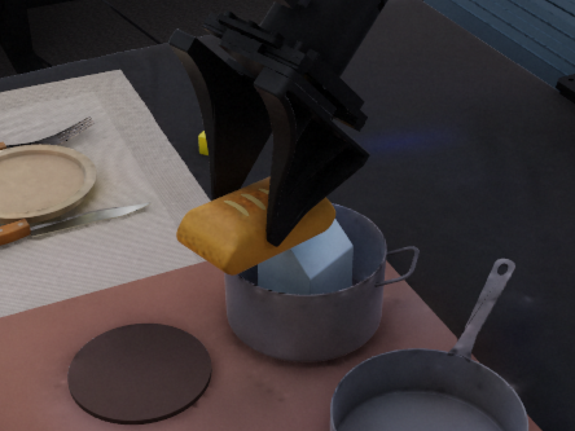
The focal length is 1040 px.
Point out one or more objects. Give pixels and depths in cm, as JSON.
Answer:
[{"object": "grey deep pot", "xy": [260, 326], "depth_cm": 70.0}, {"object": "beige round plate", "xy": [35, 181], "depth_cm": 97.3}]

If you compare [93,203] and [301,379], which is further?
[93,203]

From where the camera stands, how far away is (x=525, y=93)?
113.9 cm

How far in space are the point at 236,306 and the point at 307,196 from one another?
0.385 ft

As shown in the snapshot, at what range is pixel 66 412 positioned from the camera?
676mm

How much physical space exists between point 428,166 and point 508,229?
0.405ft

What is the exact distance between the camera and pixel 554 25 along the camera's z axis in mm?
1307

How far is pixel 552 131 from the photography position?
3.509ft

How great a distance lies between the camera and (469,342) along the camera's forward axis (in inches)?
26.23

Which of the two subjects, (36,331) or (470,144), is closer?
(36,331)

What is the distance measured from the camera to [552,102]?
112.1 cm

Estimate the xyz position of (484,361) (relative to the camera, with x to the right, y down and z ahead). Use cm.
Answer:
(14.8, 11.0, 77.9)

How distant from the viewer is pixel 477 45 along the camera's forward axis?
124.1 cm

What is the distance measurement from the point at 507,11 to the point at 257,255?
824 millimetres

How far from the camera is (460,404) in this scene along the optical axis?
2.210ft

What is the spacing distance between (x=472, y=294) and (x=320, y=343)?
0.644ft

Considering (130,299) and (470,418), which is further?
(130,299)

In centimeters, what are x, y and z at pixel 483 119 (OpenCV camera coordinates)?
(20.5, -10.0, 109.0)
